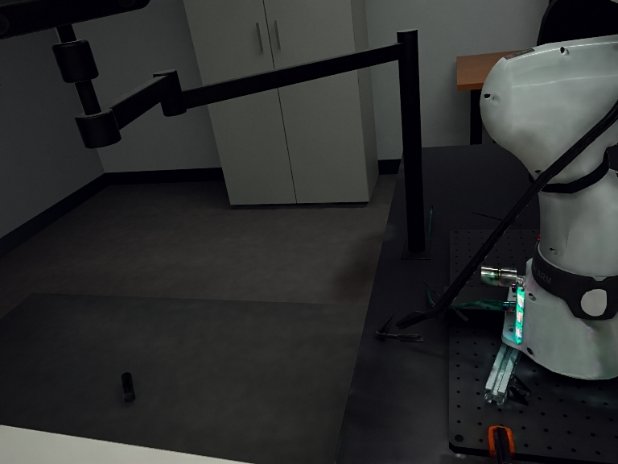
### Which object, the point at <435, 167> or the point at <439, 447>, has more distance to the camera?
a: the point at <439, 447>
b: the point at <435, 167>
b

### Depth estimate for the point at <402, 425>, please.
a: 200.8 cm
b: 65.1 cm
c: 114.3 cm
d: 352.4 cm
b

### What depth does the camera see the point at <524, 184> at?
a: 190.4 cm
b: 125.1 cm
b

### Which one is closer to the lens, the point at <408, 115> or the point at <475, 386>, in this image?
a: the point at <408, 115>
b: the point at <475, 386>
b

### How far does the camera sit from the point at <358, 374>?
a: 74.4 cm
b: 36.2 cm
a

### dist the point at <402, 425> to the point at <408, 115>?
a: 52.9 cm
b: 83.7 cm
a

